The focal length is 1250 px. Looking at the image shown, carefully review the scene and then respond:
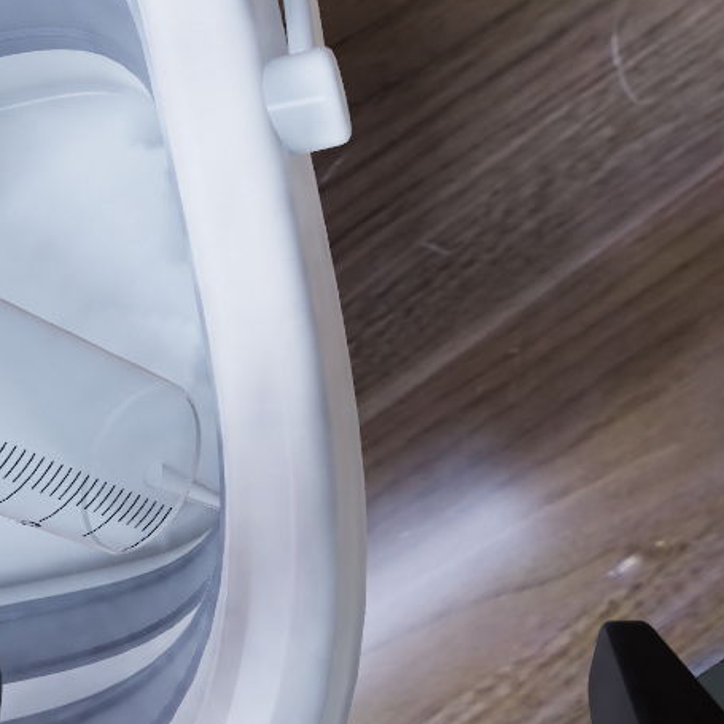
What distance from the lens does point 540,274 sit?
13.71 inches

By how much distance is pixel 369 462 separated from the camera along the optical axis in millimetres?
352

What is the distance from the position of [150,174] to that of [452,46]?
0.302 feet

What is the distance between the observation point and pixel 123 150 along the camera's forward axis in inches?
14.04

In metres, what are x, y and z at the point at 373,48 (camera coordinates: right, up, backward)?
(0.003, 0.088, -0.353)

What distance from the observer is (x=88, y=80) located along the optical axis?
354 millimetres

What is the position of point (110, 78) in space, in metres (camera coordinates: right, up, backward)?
(-0.071, 0.080, -0.350)

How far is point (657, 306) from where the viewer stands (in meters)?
0.345

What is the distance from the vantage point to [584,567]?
346 millimetres

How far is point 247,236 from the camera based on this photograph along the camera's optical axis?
0.493 ft

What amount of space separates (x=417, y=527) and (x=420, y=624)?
0.027 m

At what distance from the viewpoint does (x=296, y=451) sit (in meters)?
0.150

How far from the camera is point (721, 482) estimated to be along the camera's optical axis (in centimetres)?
34.3

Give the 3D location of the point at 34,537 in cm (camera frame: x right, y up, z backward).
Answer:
(-9.6, -5.1, -35.8)
